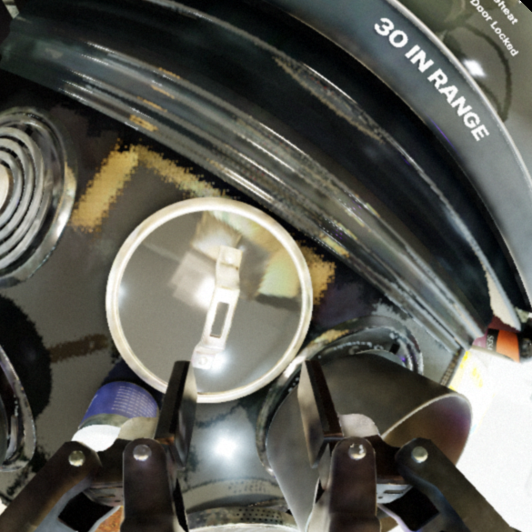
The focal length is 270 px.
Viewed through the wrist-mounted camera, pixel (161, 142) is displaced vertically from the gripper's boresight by 10.3 centimeters up.
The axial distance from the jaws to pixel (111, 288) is 9.7 centimeters.
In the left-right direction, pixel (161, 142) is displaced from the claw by 7.1 centimeters to the left.
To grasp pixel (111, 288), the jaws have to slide left.
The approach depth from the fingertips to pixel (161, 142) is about 15.3 centimeters.
